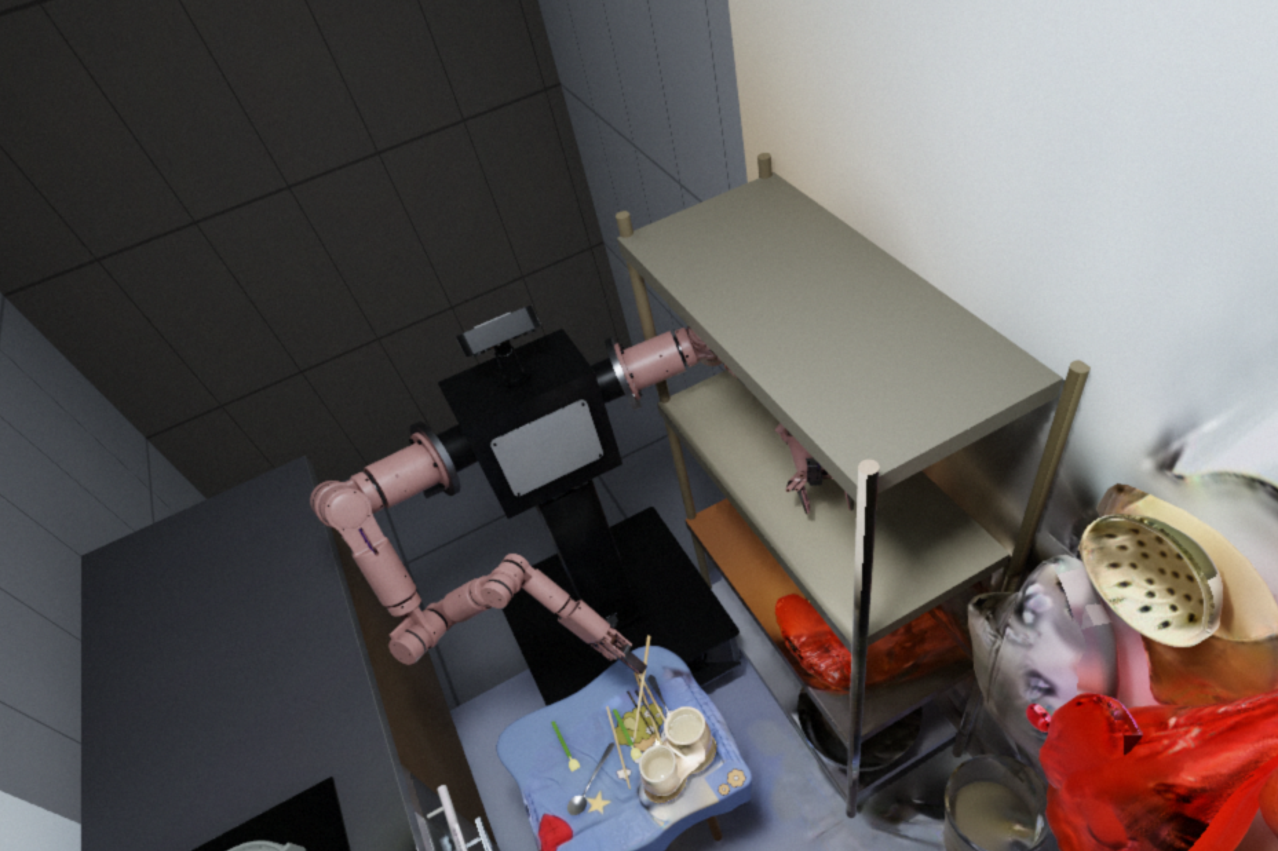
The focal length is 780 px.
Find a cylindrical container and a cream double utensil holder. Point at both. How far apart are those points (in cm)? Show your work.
Cylindrical container: at (1011, 806), depth ≈ 193.1 cm
Cream double utensil holder: at (678, 763), depth ≈ 165.8 cm
Difference across the image ≈ 83.7 cm
Depth difference = 193.1 - 165.8 = 27.3 cm
Distance = √(difference across the image² + depth difference²) = √(83.7² + 27.3²) = 88.0 cm
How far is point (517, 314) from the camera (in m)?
1.46
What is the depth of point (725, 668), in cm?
232.6
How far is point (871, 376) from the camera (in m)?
1.21
